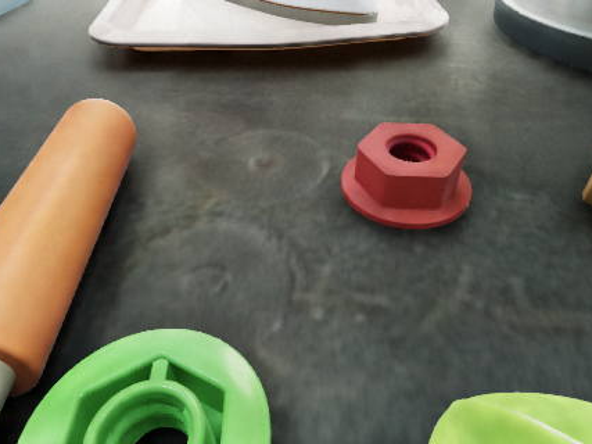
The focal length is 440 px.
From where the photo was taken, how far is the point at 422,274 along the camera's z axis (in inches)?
3.75

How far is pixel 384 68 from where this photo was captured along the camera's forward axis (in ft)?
0.567

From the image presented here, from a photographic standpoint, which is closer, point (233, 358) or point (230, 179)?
point (233, 358)

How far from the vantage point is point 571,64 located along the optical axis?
16.9cm

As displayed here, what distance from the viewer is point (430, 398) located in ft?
0.246

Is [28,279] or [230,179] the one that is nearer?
[28,279]

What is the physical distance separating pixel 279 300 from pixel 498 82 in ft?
0.413

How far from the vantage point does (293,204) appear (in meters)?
0.113

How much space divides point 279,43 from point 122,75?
2.49 inches

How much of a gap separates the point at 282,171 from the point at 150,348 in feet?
0.223

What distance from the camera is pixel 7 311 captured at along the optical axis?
6.9cm

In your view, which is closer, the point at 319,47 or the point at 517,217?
the point at 517,217

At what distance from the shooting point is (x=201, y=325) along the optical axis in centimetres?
8.7

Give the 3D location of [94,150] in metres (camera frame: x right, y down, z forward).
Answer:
(-0.047, -0.017, 0.102)

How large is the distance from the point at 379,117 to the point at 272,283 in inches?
3.04

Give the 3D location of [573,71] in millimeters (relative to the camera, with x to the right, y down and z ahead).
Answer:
(106, -58, 168)

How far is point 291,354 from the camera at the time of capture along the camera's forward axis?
0.082m
